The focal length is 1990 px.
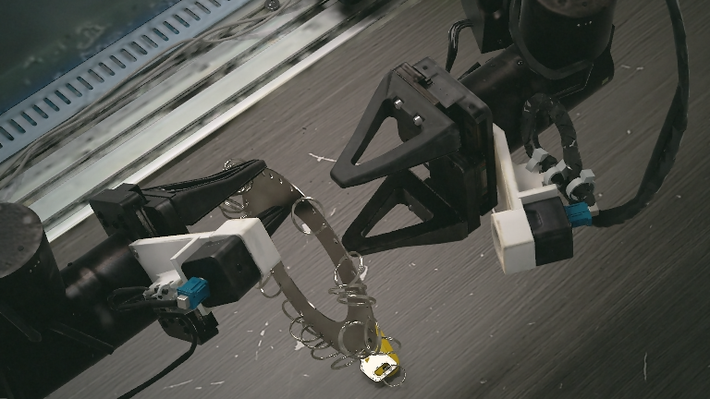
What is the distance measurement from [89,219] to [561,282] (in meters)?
0.35

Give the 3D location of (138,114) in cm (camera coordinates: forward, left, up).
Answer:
(154.9, 16.9, 6.7)

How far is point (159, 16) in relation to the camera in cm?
161.8

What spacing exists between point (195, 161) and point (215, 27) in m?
0.14

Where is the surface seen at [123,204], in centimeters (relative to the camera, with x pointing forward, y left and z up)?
(117.5, 13.7, -0.3)

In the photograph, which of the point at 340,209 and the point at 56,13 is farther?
the point at 56,13

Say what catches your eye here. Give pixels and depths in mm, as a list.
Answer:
- flat metal ring [359,328]: 1243 mm

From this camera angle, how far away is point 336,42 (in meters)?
1.59

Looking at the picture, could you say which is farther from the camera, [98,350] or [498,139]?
[498,139]

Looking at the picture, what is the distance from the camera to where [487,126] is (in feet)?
4.09

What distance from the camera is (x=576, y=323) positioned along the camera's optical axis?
1.41m

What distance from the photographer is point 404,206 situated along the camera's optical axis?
1484mm

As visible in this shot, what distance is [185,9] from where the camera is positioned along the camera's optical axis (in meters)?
1.64

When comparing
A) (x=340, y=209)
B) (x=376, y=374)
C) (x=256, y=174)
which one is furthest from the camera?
(x=340, y=209)

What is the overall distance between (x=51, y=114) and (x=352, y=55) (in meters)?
0.24

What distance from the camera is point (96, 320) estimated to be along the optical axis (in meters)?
1.17

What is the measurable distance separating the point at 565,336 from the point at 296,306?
0.21m

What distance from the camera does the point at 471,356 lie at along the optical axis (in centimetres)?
139.3
